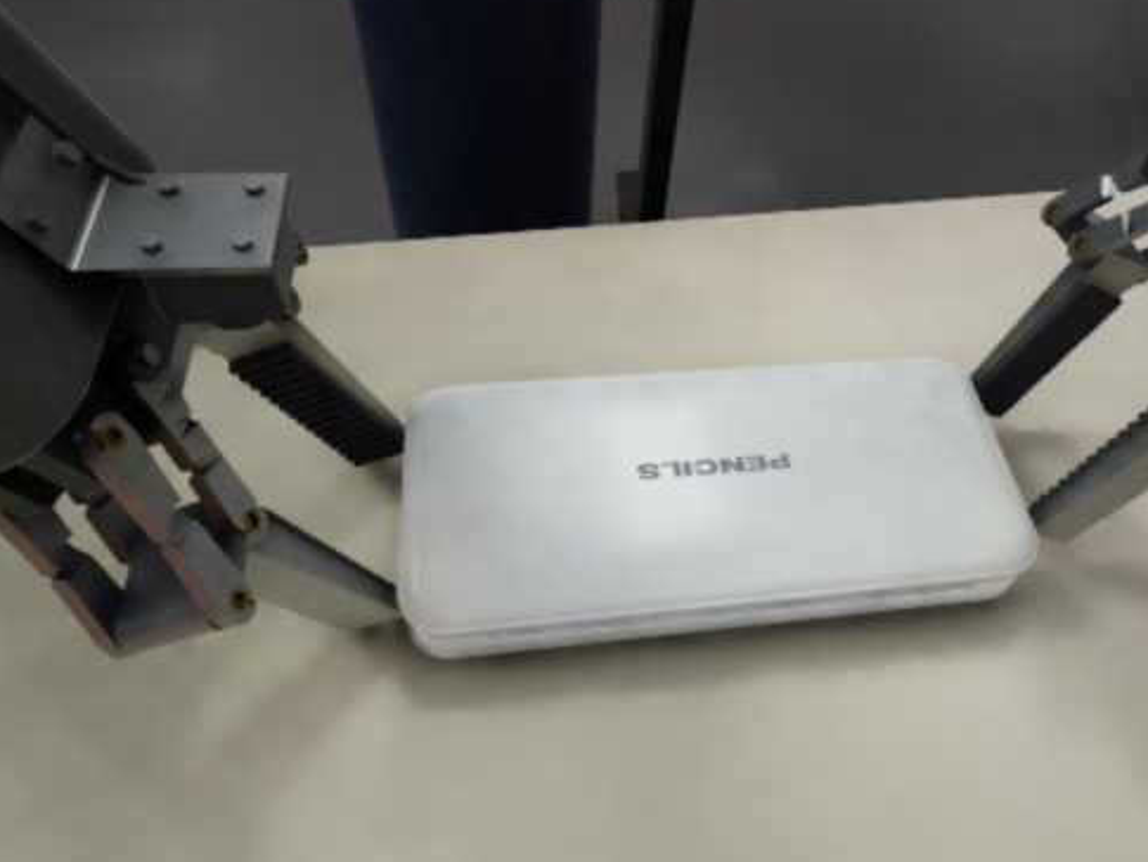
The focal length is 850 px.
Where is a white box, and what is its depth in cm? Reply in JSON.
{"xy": [524, 552], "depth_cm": 25.3}
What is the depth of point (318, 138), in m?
1.551
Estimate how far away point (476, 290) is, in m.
0.351
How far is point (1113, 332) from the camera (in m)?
0.380
